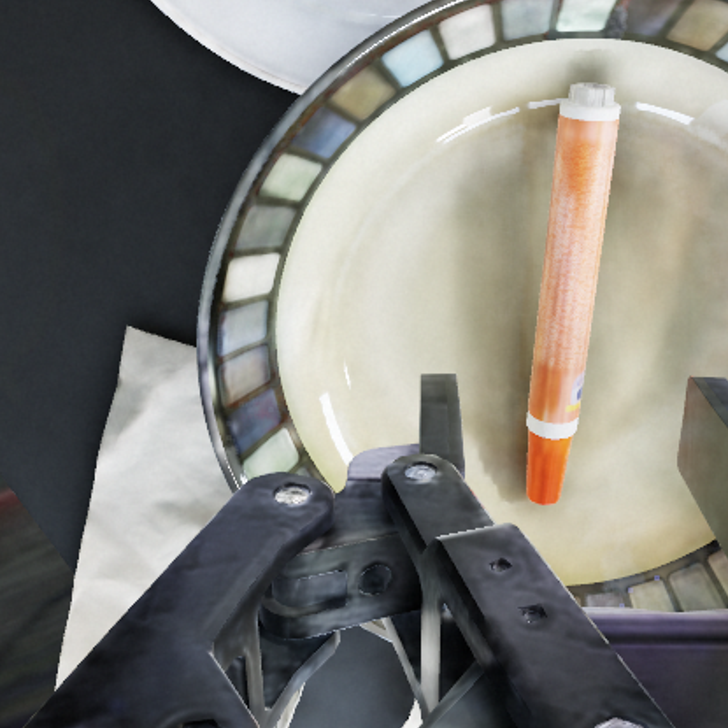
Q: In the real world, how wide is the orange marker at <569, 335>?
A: about 1.6 cm
